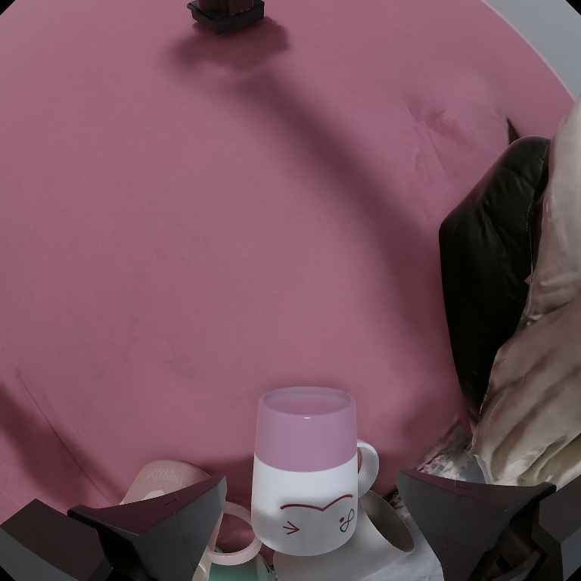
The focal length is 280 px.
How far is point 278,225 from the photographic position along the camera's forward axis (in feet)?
0.65

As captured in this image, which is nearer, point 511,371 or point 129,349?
point 511,371

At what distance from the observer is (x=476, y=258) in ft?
0.62

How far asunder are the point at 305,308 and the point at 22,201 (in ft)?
1.06

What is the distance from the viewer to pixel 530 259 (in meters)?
0.15

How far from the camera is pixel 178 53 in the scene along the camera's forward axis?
196 mm

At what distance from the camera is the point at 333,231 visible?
199mm

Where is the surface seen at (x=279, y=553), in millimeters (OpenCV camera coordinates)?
(-10, 243, 173)

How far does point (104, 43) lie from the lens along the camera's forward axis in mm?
190

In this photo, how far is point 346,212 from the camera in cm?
19.9

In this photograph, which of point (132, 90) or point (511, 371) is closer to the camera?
point (511, 371)

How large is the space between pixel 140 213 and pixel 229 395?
0.527ft

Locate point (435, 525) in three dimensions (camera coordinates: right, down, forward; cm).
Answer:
(5.8, 9.4, 7.1)

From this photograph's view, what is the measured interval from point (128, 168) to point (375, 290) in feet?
0.74

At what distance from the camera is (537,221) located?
0.14 m

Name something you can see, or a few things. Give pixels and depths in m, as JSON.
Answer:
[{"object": "white pink face mug", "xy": [296, 486], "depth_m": 0.130}]

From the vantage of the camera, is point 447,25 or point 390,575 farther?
point 447,25

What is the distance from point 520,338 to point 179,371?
25.8 centimetres
